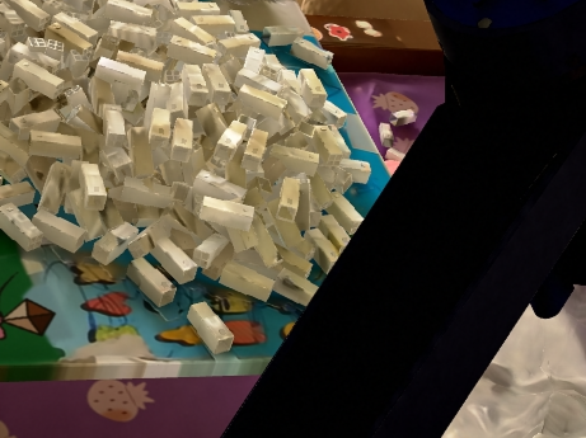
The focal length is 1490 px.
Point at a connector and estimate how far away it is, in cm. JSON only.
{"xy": [62, 147], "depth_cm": 77.3}
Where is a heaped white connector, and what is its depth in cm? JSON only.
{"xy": [135, 79], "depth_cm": 81.3}
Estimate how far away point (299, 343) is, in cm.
34.8
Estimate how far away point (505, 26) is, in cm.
35.0
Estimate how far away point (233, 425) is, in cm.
33.6
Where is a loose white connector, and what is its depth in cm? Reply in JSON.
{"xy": [218, 338], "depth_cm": 71.3}
